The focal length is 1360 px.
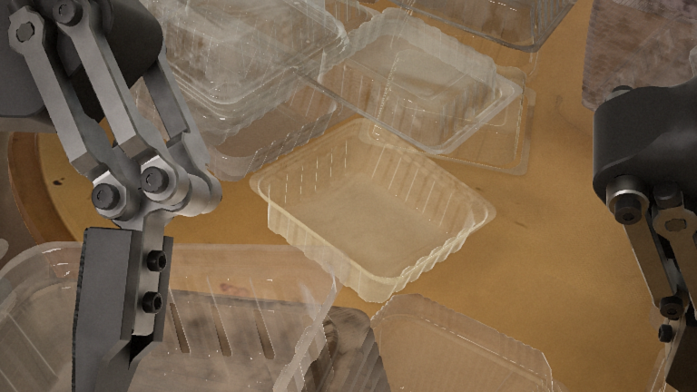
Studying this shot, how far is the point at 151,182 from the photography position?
312 millimetres

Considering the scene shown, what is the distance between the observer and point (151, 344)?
33.0 cm

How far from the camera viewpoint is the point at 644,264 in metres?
0.339

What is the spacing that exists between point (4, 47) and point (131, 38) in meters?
0.032

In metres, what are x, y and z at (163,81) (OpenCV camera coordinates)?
(-0.047, -0.029, 0.345)

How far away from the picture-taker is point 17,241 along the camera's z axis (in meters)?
1.055

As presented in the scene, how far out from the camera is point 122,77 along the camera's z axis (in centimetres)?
32.0

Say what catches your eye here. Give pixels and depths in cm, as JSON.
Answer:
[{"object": "clear plastic container", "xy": [357, 210], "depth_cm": 76.0}]

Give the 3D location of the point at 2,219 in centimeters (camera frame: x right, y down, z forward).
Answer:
(-26.7, 1.8, 105.1)

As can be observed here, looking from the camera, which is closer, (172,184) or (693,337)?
(172,184)

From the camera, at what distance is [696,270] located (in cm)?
33.8

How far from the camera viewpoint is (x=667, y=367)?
0.384 metres

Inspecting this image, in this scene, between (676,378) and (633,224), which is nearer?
(633,224)

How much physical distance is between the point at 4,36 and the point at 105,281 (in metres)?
0.068

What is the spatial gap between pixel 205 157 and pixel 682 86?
11.8cm

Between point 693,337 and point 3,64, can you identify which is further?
point 693,337

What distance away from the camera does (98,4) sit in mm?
325

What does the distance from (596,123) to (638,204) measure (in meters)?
0.028
